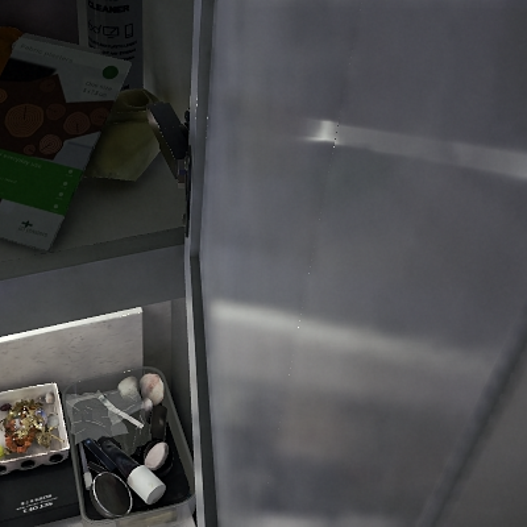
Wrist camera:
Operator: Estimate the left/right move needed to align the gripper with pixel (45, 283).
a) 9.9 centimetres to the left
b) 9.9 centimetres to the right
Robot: a)
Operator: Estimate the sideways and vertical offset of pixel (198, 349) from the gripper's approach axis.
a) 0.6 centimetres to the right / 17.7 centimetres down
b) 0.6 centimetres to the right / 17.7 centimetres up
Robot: a)
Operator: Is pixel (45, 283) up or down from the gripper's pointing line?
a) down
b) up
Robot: a)
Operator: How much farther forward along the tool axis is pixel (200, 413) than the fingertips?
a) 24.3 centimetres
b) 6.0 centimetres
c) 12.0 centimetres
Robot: a)
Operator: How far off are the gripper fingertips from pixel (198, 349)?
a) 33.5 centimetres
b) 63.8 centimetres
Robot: a)
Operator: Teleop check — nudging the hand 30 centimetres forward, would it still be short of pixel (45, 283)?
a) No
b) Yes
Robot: b)
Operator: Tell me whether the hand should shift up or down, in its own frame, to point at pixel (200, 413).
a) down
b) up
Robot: a)
